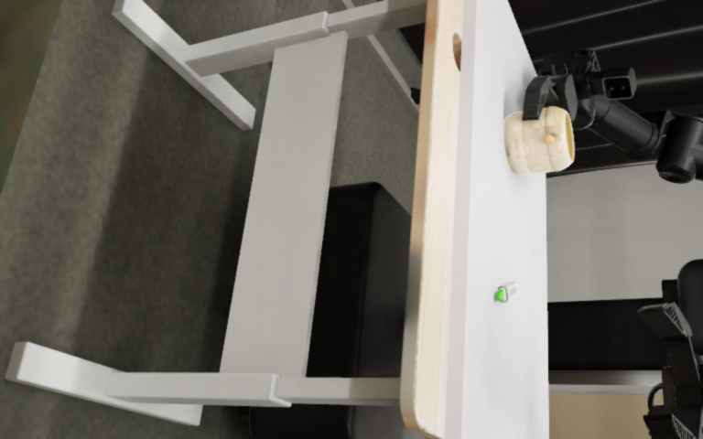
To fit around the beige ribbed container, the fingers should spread 89mm.
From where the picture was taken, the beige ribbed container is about 1115mm away.
